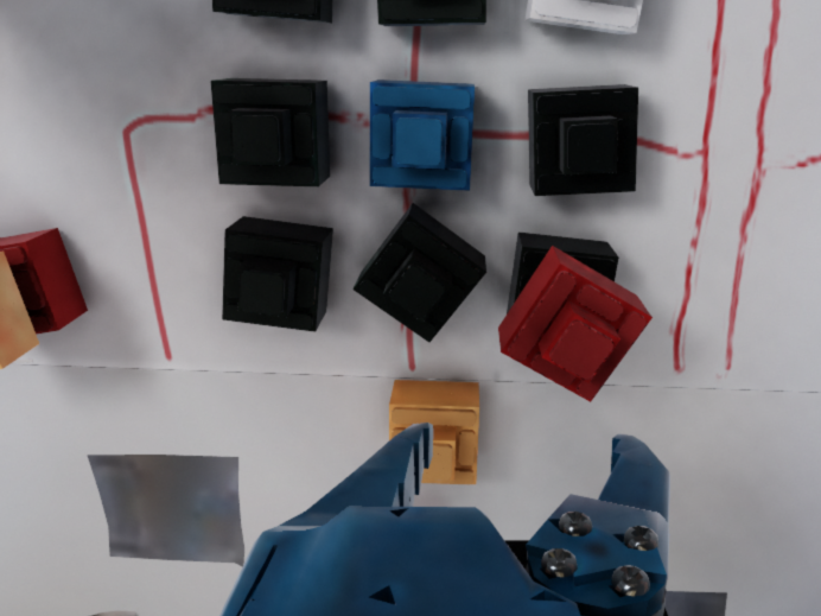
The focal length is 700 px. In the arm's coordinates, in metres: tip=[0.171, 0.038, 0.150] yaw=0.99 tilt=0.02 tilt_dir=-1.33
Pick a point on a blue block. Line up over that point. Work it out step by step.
Blue block: pixel (422, 121)
Spot straight below the gripper: (479, 320)
Error right in the picture ≈ -0.018 m
Error up in the picture ≈ 0.074 m
Picture right, in the arm's axes = (cos(yaw), sin(yaw)) = (cos(0.99), sin(0.99)) = (0.549, 0.836)
Picture up, in the arm's axes = (-sin(yaw), cos(yaw)) = (-0.836, 0.549)
Move = error right × picture right + error up × picture up = -0.018 × (0.549, 0.836) + 0.074 × (-0.836, 0.549) = (-0.072, 0.026) m
New position = tip + move = (0.171, 0.038) + (-0.072, 0.026) = (0.099, 0.064) m
Distance to move = √((-0.072)² + 0.026²) = 0.077 m
Lined up before moving (within 0.02 m)? 0.077 ≥ 0.02, so no
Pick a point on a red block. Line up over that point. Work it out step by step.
Red block: pixel (548, 321)
Spot straight below the gripper: (479, 320)
Error right in the picture ≈ 0.019 m
Error up in the picture ≈ 0.021 m
Picture right, in the arm's axes = (cos(yaw), sin(yaw)) = (cos(0.99), sin(0.99)) = (0.549, 0.836)
Picture up, in the arm's axes = (-sin(yaw), cos(yaw)) = (-0.836, 0.549)
Move = error right × picture right + error up × picture up = 0.019 × (0.549, 0.836) + 0.021 × (-0.836, 0.549) = (-0.007, 0.027) m
New position = tip + move = (0.171, 0.038) + (-0.007, 0.027) = (0.164, 0.065) m
Distance to move = √((-0.007)² + 0.027²) = 0.028 m
Lined up before moving (within 0.02 m)? 0.028 ≥ 0.02, so no
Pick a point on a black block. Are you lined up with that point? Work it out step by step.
Black block: pixel (422, 280)
Spot straight below the gripper: (479, 320)
Error right in the picture ≈ -0.018 m
Error up in the picture ≈ 0.026 m
Picture right, in the arm's axes = (cos(yaw), sin(yaw)) = (cos(0.99), sin(0.99)) = (0.549, 0.836)
Picture up, in the arm's axes = (-sin(yaw), cos(yaw)) = (-0.836, 0.549)
Move = error right × picture right + error up × picture up = -0.018 × (0.549, 0.836) + 0.026 × (-0.836, 0.549) = (-0.032, -0.001) m
New position = tip + move = (0.171, 0.038) + (-0.032, -0.001) = (0.139, 0.037) m
Distance to move = √((-0.032)² + (-0.001)²) = 0.032 m
Lined up (within 0.02 m)? 0.032 ≥ 0.02, so no
